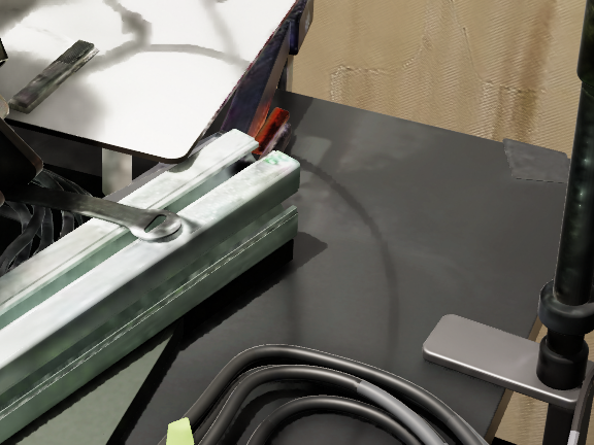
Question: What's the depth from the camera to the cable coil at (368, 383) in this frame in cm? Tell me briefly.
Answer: Approximately 89.7 cm.

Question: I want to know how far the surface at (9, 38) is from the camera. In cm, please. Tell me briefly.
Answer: Somewhere near 100.5 cm.

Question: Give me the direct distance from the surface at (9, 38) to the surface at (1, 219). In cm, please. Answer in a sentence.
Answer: They're about 8.5 cm apart.

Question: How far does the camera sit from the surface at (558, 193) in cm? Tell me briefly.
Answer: About 103.1 cm from the camera.

